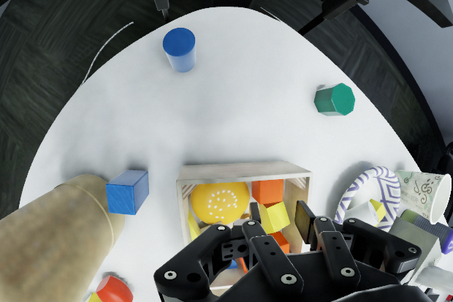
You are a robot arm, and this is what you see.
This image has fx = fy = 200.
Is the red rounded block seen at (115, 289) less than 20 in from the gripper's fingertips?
Yes.
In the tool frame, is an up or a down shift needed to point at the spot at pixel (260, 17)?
Up.
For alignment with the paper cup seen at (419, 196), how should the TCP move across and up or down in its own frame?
10.0 in to the right, 1.0 in down.
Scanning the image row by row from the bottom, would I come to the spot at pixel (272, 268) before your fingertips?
Yes.
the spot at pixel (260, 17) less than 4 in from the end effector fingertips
No.
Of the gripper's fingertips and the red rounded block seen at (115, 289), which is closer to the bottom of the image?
The red rounded block seen at (115, 289).
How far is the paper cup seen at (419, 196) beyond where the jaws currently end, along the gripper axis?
Around 2.3 in.
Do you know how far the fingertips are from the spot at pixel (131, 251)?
Around 8.2 in.
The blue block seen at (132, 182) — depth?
Around 6.6 in.
